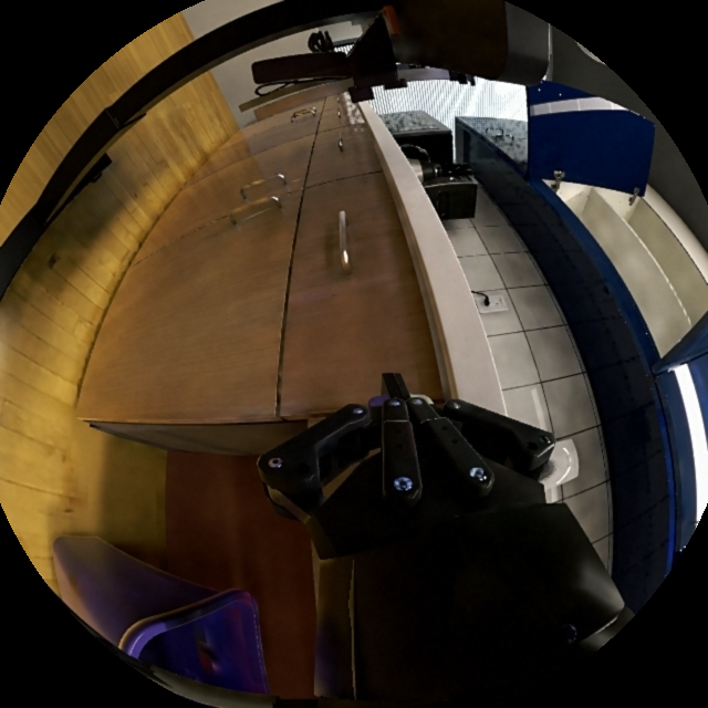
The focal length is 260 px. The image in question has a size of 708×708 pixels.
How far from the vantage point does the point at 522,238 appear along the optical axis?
1.006 m

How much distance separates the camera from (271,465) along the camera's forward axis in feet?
0.277

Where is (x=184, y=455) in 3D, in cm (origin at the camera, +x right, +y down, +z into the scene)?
(-53.8, 32.0, 67.6)

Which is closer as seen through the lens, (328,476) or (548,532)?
(548,532)

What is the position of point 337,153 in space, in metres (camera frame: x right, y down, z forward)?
(-0.038, -0.481, 0.507)

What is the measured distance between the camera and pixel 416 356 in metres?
0.245

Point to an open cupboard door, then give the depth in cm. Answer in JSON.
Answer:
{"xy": [571, 153], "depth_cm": 57.3}

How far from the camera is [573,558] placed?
2.6cm

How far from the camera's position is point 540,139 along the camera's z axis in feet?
1.885

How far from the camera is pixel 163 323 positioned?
14.30 inches

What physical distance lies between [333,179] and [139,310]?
0.468 metres

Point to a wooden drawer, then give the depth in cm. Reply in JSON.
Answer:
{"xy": [340, 160], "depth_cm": 47.9}

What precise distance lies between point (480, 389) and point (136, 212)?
1092 mm

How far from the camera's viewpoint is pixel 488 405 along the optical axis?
18.1cm

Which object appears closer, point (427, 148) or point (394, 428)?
point (394, 428)

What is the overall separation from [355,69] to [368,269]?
0.240 metres

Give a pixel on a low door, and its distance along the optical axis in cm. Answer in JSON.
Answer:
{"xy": [157, 365], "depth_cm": 32.3}

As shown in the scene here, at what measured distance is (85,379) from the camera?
0.379 metres

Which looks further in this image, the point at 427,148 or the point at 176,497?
the point at 427,148

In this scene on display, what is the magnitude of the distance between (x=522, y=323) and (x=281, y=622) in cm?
122.2
